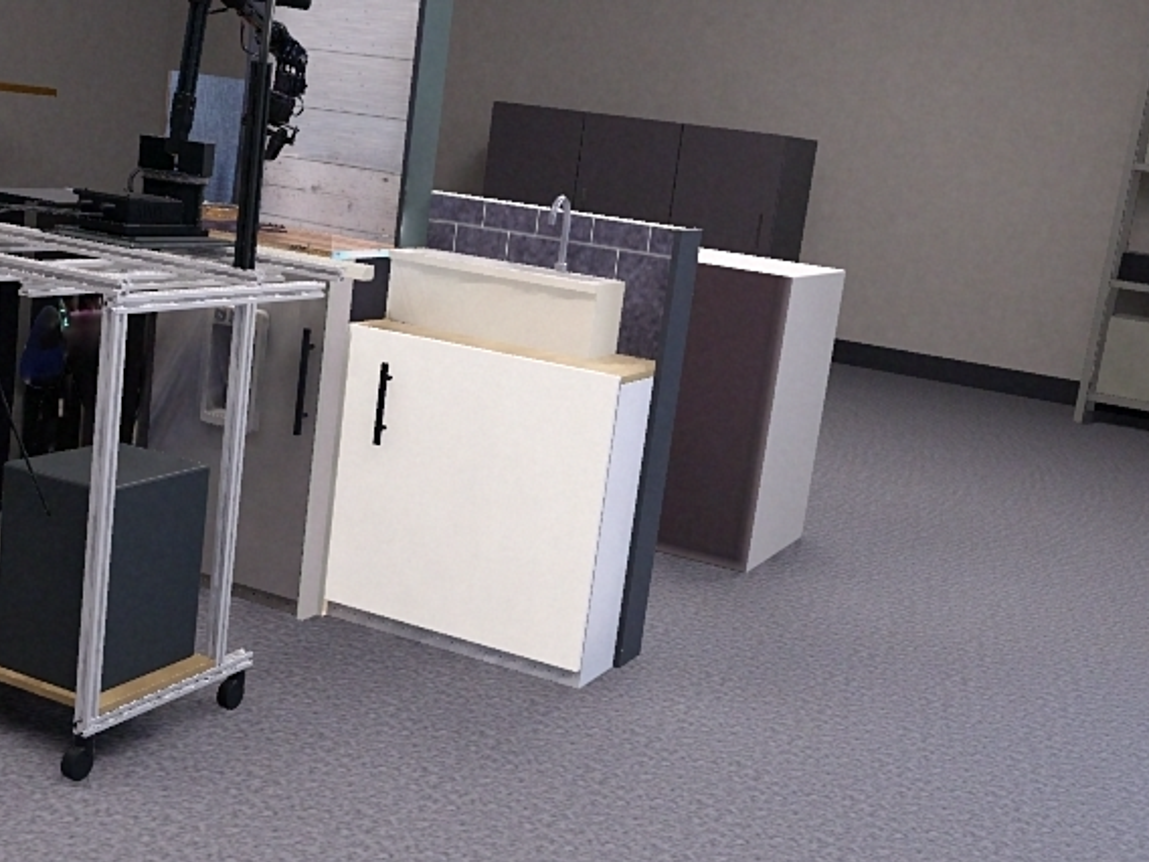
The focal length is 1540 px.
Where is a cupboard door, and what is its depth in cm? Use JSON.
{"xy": [450, 521], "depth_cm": 238.9}
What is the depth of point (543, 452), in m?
2.30
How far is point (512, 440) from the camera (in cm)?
232.1
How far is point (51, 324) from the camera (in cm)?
271.9
